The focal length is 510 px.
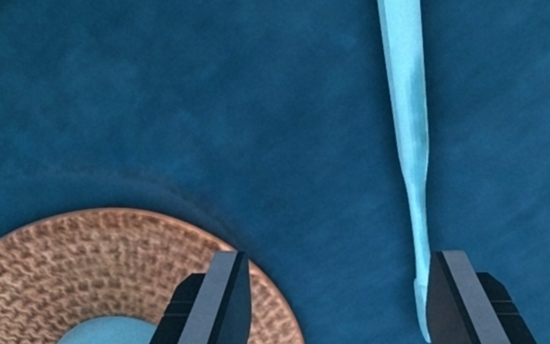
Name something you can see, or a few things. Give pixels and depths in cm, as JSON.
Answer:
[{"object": "light blue toothbrush", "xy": [409, 133], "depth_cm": 17.2}]

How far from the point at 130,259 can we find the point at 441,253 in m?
0.136

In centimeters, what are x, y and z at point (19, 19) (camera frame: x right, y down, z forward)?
(-8.6, -5.2, 18.7)

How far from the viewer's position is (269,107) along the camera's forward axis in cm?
18.9

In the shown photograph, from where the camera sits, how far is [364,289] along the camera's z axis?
0.210 meters

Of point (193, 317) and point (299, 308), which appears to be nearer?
point (193, 317)

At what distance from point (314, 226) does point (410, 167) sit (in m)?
0.047

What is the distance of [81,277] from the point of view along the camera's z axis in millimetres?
213

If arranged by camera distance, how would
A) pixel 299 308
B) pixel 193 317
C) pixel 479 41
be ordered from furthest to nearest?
1. pixel 299 308
2. pixel 479 41
3. pixel 193 317

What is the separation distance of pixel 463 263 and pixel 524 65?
99 mm

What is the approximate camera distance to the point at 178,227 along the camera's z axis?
0.202 metres

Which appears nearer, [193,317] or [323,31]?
[193,317]

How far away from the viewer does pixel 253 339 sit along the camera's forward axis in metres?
0.216

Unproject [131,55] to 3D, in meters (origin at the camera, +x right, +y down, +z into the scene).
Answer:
(-0.050, -0.041, 0.187)

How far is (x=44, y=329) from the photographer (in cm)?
22.4

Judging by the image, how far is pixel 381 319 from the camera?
21.4 cm

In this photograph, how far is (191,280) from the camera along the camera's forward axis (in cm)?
11.4

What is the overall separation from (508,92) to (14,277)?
20.3cm
